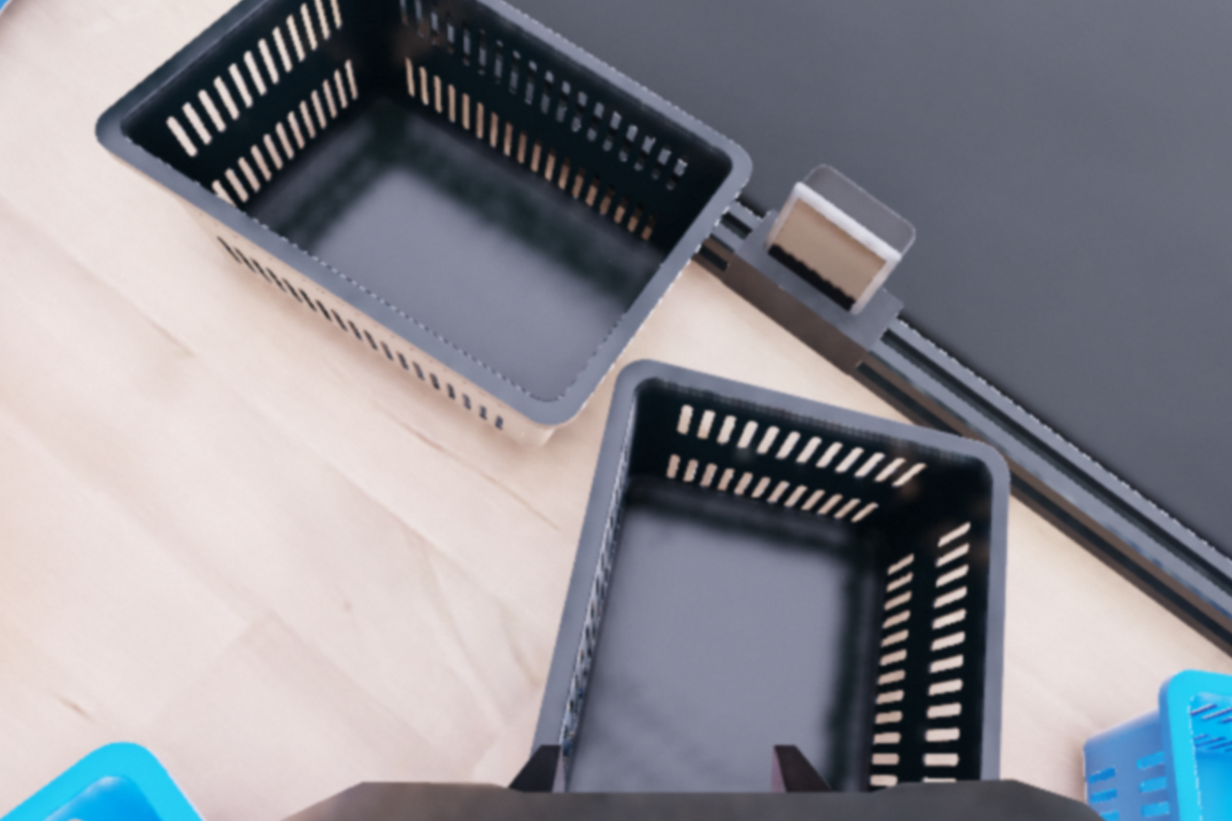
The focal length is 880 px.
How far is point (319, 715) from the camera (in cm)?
25.6
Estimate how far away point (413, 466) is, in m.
0.287
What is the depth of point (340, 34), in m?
0.301
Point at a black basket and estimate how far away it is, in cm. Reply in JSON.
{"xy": [719, 602], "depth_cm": 28.5}
